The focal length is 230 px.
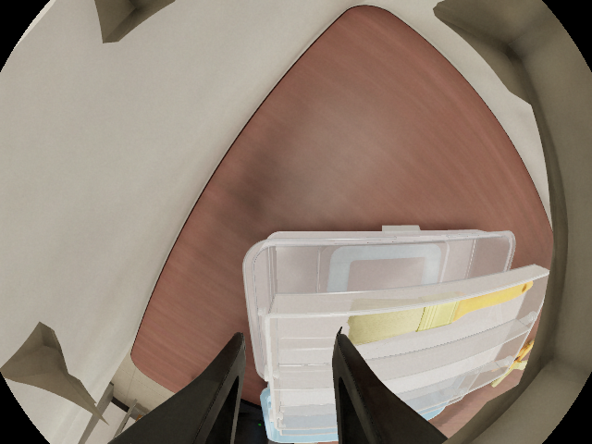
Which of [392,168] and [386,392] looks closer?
[386,392]

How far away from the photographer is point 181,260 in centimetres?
21.3

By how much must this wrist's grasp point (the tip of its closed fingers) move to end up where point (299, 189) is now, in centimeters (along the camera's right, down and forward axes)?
(0.6, -8.3, 10.4)

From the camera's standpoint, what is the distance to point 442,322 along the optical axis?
10.7 centimetres

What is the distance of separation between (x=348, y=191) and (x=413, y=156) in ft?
0.243

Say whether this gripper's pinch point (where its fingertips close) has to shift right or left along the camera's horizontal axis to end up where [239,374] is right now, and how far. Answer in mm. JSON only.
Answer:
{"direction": "left", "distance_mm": 20}

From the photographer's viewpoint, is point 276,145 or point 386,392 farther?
point 276,145

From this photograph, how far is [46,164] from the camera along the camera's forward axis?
1.1 centimetres

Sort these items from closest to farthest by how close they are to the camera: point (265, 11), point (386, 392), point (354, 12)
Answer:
point (265, 11), point (386, 392), point (354, 12)

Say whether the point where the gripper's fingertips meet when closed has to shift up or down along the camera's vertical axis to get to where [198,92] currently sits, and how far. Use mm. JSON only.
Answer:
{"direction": "up", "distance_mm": 78}

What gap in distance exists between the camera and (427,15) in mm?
126

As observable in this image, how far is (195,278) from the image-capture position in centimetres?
21.7

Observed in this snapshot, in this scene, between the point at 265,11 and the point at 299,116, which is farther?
the point at 299,116

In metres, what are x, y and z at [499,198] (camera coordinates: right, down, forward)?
(0.249, -0.029, 0.200)

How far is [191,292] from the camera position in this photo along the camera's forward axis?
221 mm

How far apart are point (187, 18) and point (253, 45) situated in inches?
1.04

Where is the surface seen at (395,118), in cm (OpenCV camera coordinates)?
(9.2, -9.5, 18.2)

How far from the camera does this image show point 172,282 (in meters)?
0.219

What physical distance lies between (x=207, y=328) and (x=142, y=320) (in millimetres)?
98

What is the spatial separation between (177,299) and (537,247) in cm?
52.7

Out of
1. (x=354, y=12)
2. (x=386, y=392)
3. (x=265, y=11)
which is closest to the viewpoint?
(x=265, y=11)

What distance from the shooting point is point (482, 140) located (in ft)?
0.604

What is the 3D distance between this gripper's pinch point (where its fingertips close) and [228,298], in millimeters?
148

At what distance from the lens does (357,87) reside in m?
0.176

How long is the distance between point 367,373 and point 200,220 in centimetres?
18.9

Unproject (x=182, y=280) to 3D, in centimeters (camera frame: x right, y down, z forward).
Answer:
(-12.1, 6.3, 21.8)

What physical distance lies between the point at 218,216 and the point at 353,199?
12.4 cm
